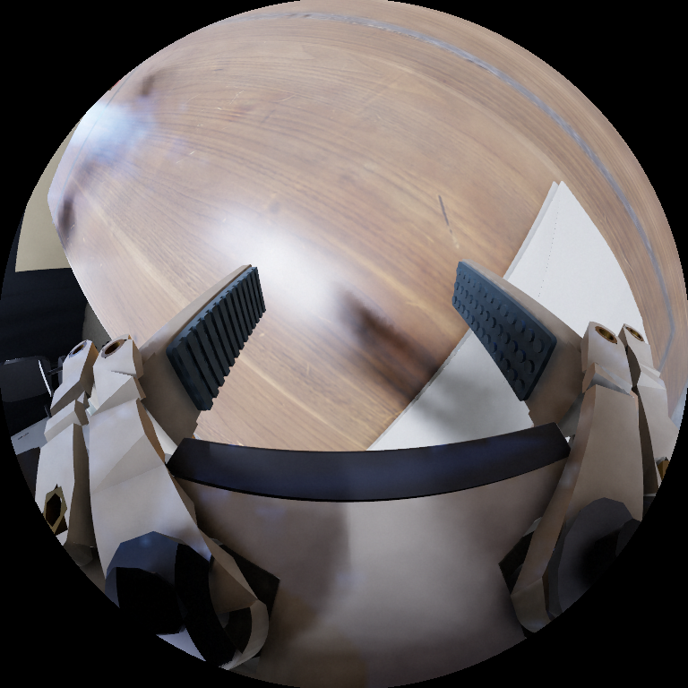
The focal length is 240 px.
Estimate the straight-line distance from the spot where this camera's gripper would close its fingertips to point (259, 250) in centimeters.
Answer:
8.9

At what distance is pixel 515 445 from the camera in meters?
0.019

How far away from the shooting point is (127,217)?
15.4 centimetres

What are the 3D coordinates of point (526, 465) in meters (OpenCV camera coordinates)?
(0.018, 0.012, 0.017)

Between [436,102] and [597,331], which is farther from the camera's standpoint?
[436,102]

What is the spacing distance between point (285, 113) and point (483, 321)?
8.10 inches

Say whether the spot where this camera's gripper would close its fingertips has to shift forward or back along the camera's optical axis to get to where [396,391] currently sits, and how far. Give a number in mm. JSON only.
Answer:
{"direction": "forward", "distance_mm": 62}

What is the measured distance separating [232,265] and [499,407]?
0.730 feet

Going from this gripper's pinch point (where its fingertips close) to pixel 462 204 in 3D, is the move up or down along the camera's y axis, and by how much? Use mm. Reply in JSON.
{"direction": "up", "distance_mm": 63}

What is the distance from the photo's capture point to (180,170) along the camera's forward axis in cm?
14.0

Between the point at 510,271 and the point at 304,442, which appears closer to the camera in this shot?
the point at 510,271

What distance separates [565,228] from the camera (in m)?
0.112

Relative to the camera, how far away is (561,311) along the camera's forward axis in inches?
5.00

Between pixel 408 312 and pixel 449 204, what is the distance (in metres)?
0.080

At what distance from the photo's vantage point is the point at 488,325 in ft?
0.207

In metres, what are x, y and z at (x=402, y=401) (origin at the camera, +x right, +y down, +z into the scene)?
(0.041, 0.041, 0.161)

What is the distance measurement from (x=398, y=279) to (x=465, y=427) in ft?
0.385

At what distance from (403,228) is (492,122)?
0.136 m

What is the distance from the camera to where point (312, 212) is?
0.461 feet

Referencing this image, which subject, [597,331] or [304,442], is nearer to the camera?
[597,331]

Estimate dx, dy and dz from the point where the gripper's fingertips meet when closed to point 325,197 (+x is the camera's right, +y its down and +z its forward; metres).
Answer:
(-0.018, -0.066, 0.039)

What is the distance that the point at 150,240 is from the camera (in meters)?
0.157

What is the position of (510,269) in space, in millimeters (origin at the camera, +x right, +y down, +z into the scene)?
(114, -51, 131)

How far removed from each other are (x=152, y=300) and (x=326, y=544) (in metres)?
0.241

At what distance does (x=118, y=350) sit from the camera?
0.029 meters
